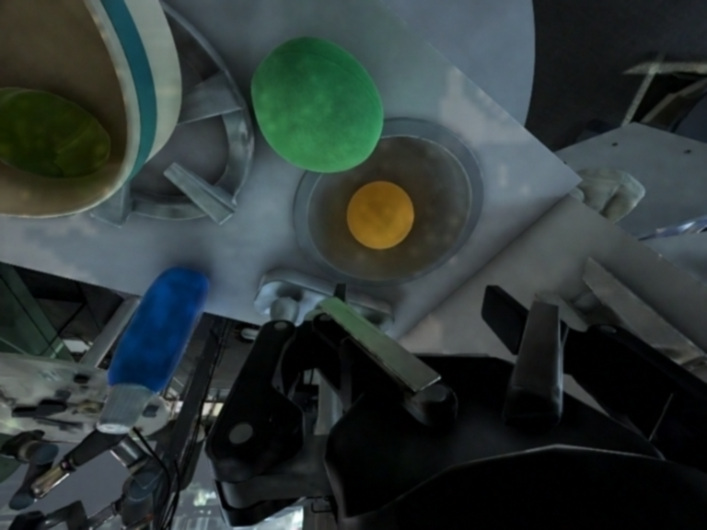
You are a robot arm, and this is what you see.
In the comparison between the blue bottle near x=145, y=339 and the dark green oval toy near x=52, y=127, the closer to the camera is the dark green oval toy.
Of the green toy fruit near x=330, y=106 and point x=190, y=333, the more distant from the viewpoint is point x=190, y=333.
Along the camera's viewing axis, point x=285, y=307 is 0.25 m out.
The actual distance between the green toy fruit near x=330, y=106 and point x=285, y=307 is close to 0.18 m.
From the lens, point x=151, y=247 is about 0.23 m away.
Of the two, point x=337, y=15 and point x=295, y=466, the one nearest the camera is point x=295, y=466.
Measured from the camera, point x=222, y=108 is 0.15 m away.
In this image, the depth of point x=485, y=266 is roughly 0.28 m.
